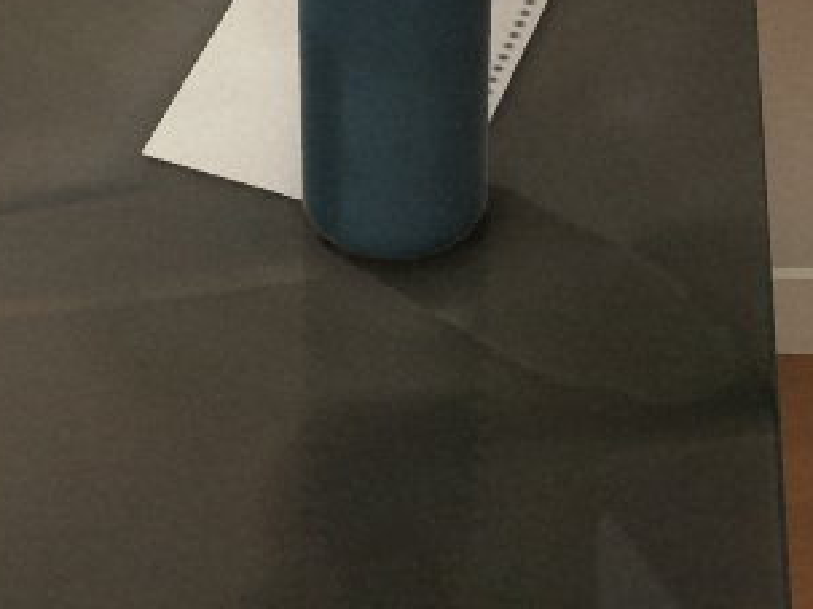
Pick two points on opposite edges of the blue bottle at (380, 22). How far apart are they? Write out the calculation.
Physical size ≈ 6.8 cm
Opposite edges: (298, 22), (491, 22)
Size in pixels = 491 - 298 = 193 px
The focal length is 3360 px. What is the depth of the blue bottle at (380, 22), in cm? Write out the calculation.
Depth = focal length · physical size / size in pixels = 3360 · 6.8 / 193 = 118.4 cm
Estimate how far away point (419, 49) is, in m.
1.17
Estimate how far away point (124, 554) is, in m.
1.12
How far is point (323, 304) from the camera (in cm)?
121.9
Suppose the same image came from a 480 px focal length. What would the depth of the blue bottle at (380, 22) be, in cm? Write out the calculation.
Depth = focal length · physical size / size in pixels = 480 · 6.8 / 193 = 16.9 cm
